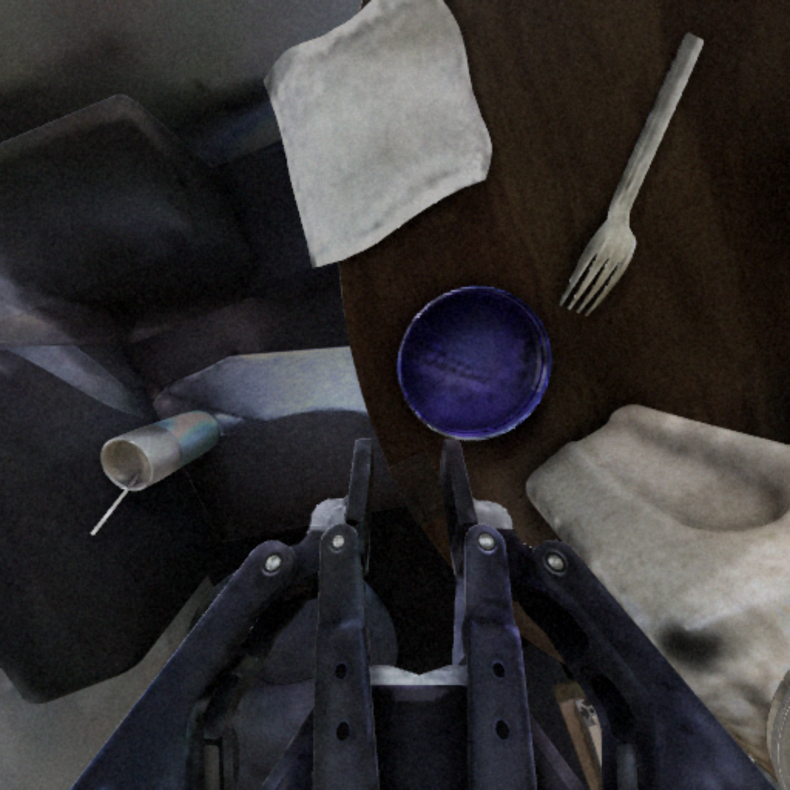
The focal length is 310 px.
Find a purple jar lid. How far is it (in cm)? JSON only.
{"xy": [452, 377], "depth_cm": 19.9}
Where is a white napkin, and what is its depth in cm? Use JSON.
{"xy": [375, 94], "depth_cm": 16.4}
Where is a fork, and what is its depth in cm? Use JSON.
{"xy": [602, 244], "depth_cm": 17.2}
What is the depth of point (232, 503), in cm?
105.3
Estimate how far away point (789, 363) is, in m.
0.198
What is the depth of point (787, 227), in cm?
18.3
